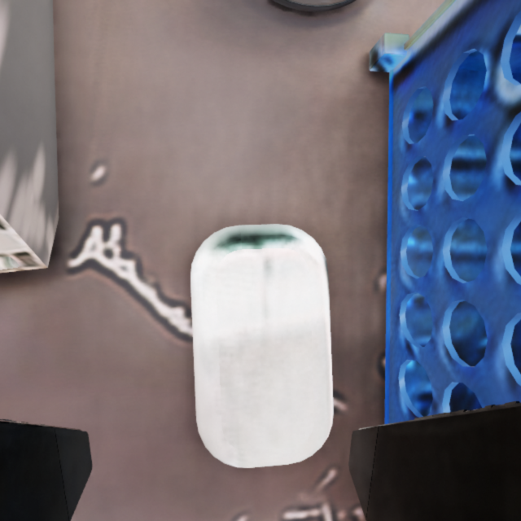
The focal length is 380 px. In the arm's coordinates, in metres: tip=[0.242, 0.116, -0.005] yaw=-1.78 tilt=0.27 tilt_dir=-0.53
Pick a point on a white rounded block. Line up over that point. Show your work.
White rounded block: pixel (243, 408)
Spot straight below the gripper: (213, 358)
Error right in the picture ~ 0.012 m
Error up in the picture ~ -0.021 m
Picture right, in the arm's axes = (cos(yaw), sin(yaw)) = (cos(-1.78), sin(-1.78)) = (-0.208, -0.978)
Picture up, in the arm's axes = (-sin(yaw), cos(yaw)) = (0.978, -0.208)
Move = error right * picture right + error up * picture up = 0.012 * (-0.208, -0.978) + (-0.021) * (0.978, -0.208) = (-0.023, -0.007) m
Target = tip + move = (0.242, 0.116) + (-0.023, -0.007) = (0.219, 0.109) m
Distance to move = sqrt((-0.023)**2 + (-0.007)**2) = 0.024 m
Lined up before moving (within 0.02 m)? 0.024 >= 0.02, so no
